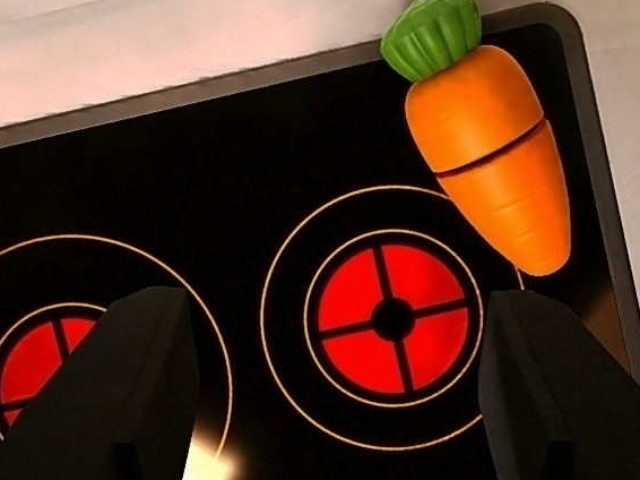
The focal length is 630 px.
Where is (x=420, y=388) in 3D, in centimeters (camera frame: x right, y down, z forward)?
(3.4, 5.1, 21.7)

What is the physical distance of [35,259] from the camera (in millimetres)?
218

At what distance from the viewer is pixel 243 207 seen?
215 mm

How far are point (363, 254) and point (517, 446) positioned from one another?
0.416 feet

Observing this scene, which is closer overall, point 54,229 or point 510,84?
point 510,84

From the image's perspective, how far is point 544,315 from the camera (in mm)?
100

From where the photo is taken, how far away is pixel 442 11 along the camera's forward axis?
170 mm

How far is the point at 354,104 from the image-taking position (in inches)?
8.32

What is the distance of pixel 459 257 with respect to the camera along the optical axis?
214 millimetres

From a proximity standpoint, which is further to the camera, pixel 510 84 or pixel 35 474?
pixel 510 84

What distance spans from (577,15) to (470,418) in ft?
0.465

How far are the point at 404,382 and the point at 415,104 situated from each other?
3.72 inches

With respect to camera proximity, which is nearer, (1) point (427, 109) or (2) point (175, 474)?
(2) point (175, 474)

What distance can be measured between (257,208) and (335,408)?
7.3 cm

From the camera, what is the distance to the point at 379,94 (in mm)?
211

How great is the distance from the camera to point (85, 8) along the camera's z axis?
215 mm

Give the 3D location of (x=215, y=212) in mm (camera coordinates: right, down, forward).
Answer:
(-35, -9, 215)
